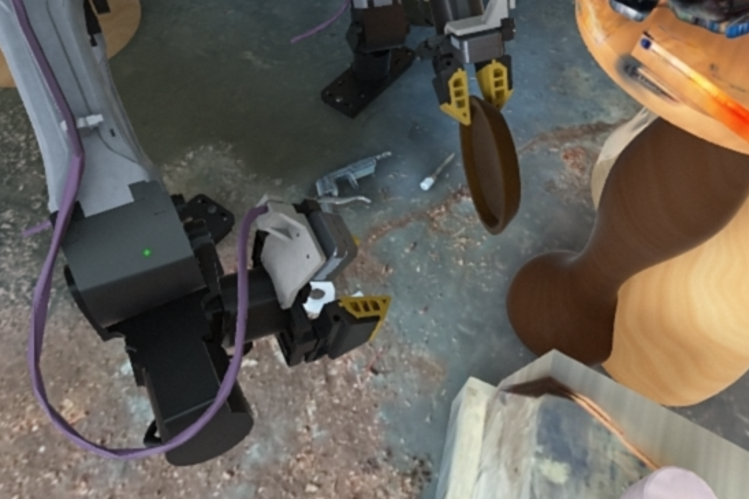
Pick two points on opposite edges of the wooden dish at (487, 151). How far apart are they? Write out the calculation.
Real span ≈ 14.6 cm
Opposite edges: (479, 97), (502, 232)
Span in pixels = √((502 - 479)² + (232 - 97)²) = 137 px
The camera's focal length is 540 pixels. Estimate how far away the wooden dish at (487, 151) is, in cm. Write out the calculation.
Distance = focal length · real span / span in pixels = 540 · 14.6 / 137 = 57.5 cm
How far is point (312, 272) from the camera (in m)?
0.39
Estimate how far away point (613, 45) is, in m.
0.36
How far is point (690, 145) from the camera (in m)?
0.43
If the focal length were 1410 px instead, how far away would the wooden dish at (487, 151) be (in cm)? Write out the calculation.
Distance = focal length · real span / span in pixels = 1410 · 14.6 / 137 = 150.3 cm
